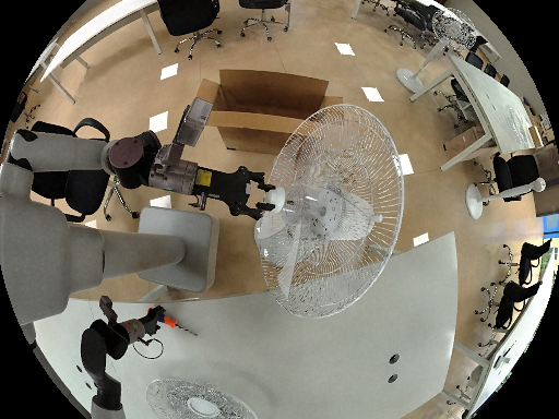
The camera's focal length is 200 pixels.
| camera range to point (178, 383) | 46.5 centimeters |
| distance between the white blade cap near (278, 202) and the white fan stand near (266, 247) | 93.8 centimeters |
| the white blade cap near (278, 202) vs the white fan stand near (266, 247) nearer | the white blade cap |
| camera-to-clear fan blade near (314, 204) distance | 34.3 centimeters |
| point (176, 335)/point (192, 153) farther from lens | point (192, 153) |
